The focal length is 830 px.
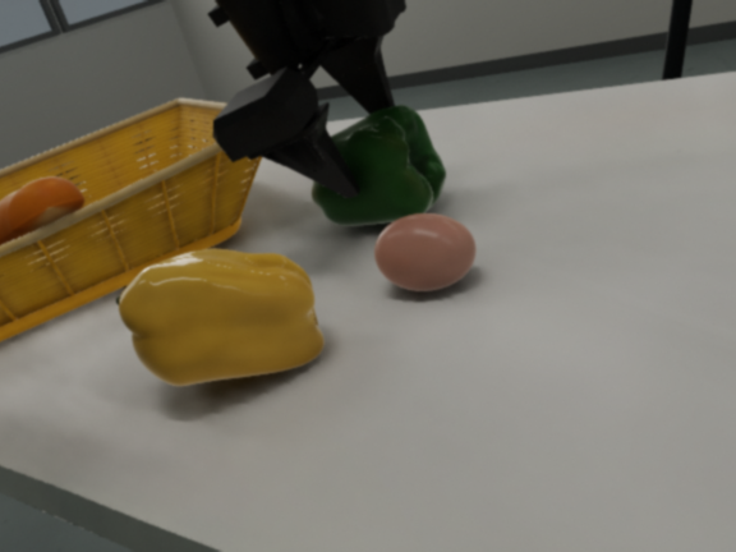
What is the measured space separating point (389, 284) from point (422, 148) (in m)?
0.136

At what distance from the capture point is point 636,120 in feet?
2.147

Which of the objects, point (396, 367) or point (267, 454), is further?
point (396, 367)

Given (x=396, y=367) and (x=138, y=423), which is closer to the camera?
(x=396, y=367)

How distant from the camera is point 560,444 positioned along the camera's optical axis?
31.4cm

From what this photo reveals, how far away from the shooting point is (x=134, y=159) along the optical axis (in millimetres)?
901

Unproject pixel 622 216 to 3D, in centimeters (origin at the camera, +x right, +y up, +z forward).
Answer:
(15.2, 3.5, 49.1)

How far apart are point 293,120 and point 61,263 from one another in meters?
0.241

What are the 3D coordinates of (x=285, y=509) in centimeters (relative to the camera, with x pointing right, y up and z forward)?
(-3.3, -9.2, 32.9)

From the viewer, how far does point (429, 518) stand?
0.298 meters

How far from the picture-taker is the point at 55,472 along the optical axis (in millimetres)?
414

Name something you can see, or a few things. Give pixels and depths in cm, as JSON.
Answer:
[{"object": "pinkish-brown egg", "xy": [409, 251], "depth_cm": 45.3}, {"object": "yellow pepper", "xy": [240, 302], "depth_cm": 40.7}]

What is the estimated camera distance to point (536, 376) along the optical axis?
0.361 metres

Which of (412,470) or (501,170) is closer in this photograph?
(412,470)

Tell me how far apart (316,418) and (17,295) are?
331 millimetres

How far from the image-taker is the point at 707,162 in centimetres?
52.8

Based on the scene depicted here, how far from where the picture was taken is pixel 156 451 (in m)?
0.402

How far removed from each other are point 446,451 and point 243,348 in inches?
4.99
